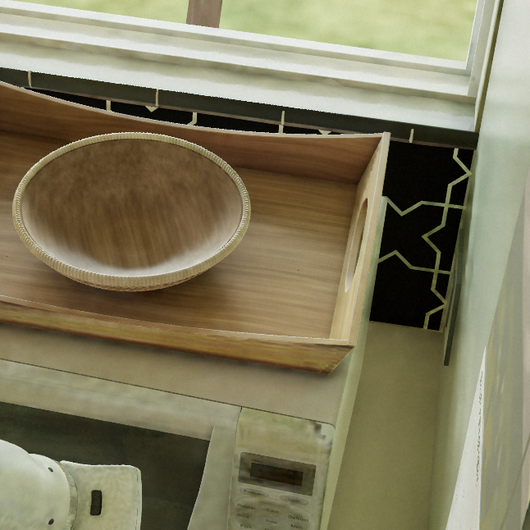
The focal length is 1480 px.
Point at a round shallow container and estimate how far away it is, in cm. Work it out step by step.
Location: (93, 232)
Opposite edges: (12, 211), (250, 211)
Size in pixels = 250 - 12 = 238 px
Real size ~ 24.9 cm
Distance from the camera = focal length * real size / size in pixels = 1480 * 24.9 / 238 = 154.8 cm
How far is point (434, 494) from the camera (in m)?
1.673
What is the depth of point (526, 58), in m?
1.251
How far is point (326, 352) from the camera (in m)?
1.437
